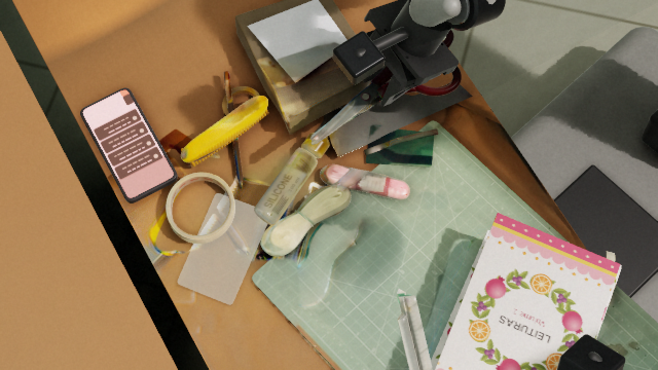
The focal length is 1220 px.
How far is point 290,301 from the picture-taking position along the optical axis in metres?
1.416

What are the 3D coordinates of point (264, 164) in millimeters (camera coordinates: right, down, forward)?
(-79, -25, 1490)

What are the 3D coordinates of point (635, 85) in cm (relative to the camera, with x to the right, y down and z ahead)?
(52.7, -17.0, 209.1)

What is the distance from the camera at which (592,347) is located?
102.5cm

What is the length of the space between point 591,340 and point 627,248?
3.192 feet

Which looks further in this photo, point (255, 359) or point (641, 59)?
point (641, 59)

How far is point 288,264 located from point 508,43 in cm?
107.6

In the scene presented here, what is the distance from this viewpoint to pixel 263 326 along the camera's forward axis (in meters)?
1.410

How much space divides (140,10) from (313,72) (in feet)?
0.850

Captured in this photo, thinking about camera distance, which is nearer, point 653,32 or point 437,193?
point 437,193

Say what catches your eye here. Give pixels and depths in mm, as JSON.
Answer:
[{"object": "cream masking tape roll", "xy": [231, 214], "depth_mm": 1447}, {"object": "translucent plastic card", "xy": [222, 259], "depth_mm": 1440}, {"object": "smartphone", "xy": [134, 142], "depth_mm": 1498}, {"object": "long scissors", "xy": [372, 90], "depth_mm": 1429}, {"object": "yellow brush", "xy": [212, 135], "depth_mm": 1467}]

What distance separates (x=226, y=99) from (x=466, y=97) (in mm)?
298

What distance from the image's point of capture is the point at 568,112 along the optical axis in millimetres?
2076

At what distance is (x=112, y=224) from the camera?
2244mm

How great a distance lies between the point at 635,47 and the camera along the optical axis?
212.0cm

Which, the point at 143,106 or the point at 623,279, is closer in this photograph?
the point at 143,106

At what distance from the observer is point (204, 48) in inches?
61.32

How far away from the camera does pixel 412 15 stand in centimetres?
130.2
